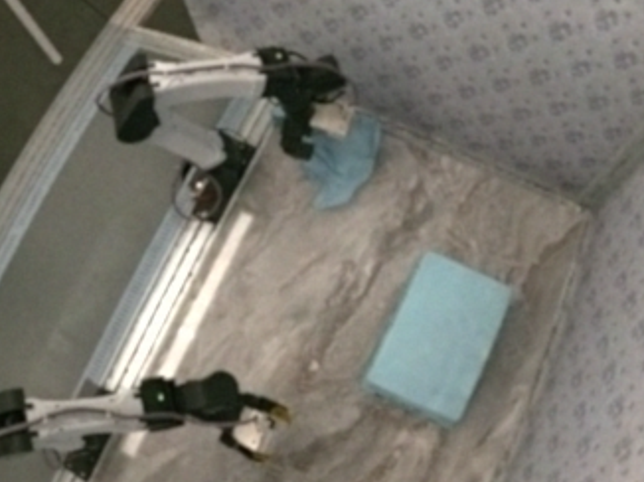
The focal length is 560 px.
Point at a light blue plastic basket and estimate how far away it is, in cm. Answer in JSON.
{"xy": [423, 350], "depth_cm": 96.2}
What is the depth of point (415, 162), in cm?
116.6
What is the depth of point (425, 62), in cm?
100.2
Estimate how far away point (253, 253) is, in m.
1.149
